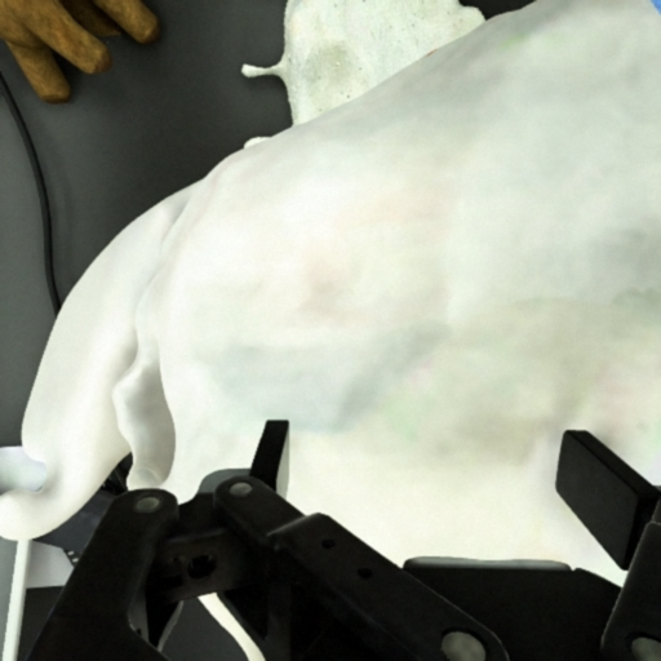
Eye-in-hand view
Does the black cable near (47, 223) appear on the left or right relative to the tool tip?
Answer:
left
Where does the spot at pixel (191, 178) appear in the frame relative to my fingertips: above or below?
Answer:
above
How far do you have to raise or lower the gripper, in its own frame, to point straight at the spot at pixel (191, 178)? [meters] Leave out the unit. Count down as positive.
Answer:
-0.105
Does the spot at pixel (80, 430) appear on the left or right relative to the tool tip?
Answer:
left
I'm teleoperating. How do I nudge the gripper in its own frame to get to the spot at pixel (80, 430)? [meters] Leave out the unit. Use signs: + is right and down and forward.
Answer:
-0.203, 0.073, 0.158
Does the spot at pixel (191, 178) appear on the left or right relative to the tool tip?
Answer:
left
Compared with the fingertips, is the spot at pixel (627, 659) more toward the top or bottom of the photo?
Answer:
bottom
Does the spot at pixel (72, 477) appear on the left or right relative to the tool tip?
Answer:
left
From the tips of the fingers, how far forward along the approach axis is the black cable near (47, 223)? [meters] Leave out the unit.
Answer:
0.306
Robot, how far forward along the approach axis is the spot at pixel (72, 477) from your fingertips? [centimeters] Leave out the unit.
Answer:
16.1
